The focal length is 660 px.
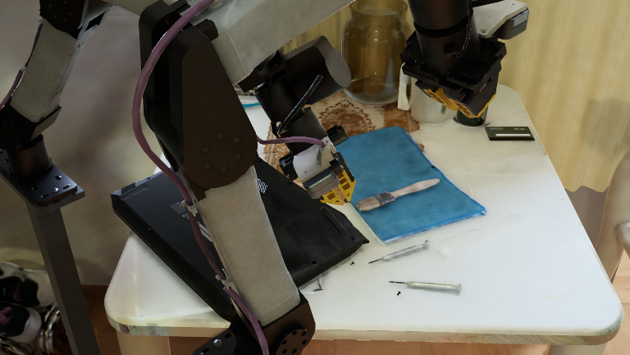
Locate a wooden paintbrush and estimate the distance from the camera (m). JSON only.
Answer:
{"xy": [373, 201], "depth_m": 1.079}

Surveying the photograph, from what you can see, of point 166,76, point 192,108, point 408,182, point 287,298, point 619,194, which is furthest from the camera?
point 619,194

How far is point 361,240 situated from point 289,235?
107 mm

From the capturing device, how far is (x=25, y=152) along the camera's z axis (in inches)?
42.63

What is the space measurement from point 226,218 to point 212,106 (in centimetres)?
12.6

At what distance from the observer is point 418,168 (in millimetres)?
1172

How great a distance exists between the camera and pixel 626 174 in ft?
4.573

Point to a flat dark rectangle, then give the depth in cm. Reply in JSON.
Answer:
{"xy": [519, 131], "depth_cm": 128.6}

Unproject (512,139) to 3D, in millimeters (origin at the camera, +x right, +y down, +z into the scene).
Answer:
(377, -73, 1264)

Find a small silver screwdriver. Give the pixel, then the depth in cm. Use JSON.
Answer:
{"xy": [424, 284], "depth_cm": 93.4}

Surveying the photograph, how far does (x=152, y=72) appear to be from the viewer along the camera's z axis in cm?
51.6

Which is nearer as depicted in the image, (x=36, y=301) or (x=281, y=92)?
(x=281, y=92)

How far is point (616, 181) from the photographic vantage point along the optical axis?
1.417m

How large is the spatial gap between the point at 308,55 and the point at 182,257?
34.9 cm

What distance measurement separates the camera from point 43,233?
118.2 cm

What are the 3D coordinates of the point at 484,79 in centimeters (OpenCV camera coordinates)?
(16.3, -9.4, 63.5)

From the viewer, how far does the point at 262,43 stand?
50.4cm

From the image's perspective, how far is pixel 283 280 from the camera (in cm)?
65.7

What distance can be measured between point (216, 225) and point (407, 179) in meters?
0.617

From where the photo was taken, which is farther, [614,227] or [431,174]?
[614,227]
